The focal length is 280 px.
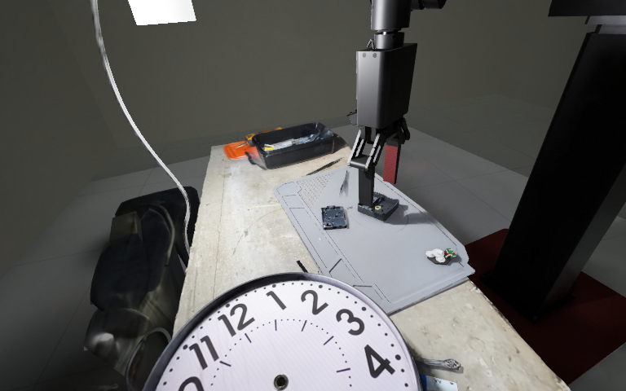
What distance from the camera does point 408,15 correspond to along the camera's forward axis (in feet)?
1.102

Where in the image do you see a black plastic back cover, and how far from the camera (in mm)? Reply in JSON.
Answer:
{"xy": [332, 221], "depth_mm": 487}

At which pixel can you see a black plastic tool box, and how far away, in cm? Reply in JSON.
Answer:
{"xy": [279, 136], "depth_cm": 74.4}

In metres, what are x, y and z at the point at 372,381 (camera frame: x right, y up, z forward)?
(0.054, -0.167, 0.254)

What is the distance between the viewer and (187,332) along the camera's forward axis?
1.021 ft

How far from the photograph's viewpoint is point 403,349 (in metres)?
0.273

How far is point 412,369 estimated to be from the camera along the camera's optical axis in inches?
9.97

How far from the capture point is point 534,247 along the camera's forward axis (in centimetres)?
78.5

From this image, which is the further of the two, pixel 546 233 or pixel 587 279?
pixel 587 279

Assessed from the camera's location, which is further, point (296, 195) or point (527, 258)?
point (527, 258)

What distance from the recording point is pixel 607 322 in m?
0.821

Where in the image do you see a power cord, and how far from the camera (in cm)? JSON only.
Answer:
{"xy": [96, 17], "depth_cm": 28.2}

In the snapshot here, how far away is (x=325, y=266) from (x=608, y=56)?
0.679 meters

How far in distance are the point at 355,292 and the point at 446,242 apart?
190 mm

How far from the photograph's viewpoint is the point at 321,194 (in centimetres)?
56.7

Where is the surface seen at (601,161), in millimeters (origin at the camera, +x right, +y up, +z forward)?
(611, 71, 599)

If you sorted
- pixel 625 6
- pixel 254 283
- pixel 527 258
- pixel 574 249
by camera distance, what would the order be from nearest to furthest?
pixel 254 283 → pixel 625 6 → pixel 574 249 → pixel 527 258

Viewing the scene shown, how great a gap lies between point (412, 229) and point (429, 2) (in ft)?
1.459

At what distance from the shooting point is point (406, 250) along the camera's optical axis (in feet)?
1.381

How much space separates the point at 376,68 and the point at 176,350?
1.273 feet
